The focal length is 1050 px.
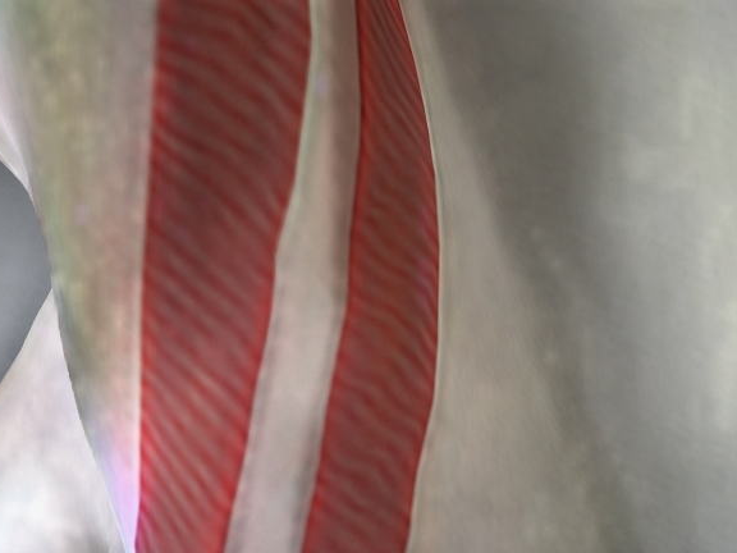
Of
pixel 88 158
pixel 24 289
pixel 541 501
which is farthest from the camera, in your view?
pixel 24 289

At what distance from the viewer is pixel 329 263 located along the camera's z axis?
95mm

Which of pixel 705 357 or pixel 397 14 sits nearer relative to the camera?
pixel 397 14

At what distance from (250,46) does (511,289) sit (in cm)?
5.1

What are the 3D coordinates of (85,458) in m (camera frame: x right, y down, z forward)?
(-0.035, 0.023, 0.129)

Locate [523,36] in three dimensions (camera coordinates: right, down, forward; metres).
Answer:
(0.018, -0.028, 0.122)

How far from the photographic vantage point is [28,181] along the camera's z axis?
0.337 ft

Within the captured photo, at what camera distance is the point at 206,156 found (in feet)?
0.28

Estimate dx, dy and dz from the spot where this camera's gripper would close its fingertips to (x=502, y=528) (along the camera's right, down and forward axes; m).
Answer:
(0.016, 0.003, 0.010)

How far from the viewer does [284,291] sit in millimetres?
92

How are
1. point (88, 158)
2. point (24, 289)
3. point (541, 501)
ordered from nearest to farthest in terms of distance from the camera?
point (88, 158) < point (541, 501) < point (24, 289)

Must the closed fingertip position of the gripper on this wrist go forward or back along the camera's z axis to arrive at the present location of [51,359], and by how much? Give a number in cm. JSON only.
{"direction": "forward", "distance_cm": 2.1}

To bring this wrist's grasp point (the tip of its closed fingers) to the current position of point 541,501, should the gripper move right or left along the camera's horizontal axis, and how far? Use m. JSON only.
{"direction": "right", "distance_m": 0.022}

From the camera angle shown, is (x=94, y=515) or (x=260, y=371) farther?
(x=94, y=515)

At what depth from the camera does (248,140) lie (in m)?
0.09

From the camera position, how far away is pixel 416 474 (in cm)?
10.6

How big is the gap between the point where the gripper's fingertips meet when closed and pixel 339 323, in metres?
0.03

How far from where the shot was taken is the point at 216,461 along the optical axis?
9.2 cm

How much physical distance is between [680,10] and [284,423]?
74 millimetres

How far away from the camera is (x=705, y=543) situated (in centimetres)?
14.4

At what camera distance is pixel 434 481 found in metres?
0.11

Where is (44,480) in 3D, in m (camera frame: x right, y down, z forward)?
(-0.042, 0.026, 0.135)

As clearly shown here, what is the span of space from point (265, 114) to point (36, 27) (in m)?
0.02

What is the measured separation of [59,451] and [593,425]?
0.222 feet

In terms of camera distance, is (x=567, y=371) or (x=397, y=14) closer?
(x=397, y=14)
